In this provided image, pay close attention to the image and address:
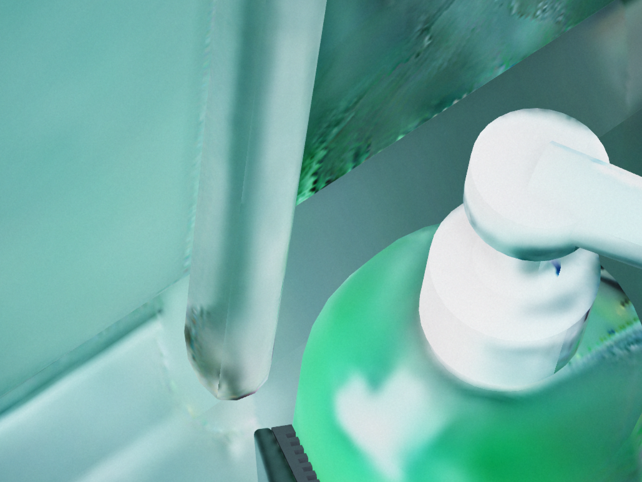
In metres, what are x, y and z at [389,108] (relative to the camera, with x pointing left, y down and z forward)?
(-0.016, -0.030, 0.694)

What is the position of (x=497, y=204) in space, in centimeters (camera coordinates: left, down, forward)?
(-3.0, -0.6, 51.0)

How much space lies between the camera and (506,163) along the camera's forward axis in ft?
1.686

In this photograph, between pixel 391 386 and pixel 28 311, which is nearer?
pixel 391 386

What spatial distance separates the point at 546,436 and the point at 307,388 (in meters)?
0.049

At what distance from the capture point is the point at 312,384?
57.5cm

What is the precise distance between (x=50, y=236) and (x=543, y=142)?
145mm

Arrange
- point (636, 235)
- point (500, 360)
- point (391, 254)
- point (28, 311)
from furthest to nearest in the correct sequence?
point (28, 311) → point (391, 254) → point (500, 360) → point (636, 235)

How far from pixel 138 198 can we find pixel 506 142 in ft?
0.471

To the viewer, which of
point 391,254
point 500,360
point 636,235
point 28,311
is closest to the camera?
point 636,235

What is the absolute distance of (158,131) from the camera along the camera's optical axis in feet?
2.045

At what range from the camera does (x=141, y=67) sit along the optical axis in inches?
23.52

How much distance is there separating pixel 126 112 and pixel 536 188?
0.406ft

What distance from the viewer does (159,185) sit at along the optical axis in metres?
0.643

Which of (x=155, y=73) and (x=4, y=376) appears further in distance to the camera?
(x=4, y=376)

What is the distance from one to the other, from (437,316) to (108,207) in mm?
115

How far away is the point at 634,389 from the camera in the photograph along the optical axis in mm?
568

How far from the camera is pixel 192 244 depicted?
677 millimetres

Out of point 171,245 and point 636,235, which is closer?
point 636,235

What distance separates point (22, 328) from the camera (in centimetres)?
65.1

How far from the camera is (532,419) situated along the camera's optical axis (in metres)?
0.556

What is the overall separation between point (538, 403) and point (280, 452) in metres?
0.051

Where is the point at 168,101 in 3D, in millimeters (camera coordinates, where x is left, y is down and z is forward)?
(31, -28, 617)
